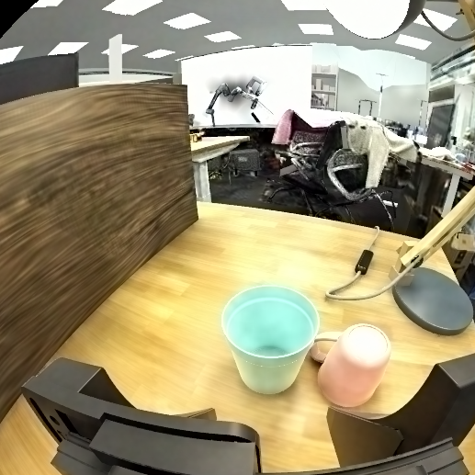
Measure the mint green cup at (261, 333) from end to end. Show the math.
Physical span ≈ 7.1 cm
Opposite edges: (222, 313), (305, 356)
Apparent span = √((305 - 222)² + (356 - 313)²) = 93 px
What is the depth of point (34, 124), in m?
0.14
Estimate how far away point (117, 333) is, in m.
0.25
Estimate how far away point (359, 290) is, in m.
0.33
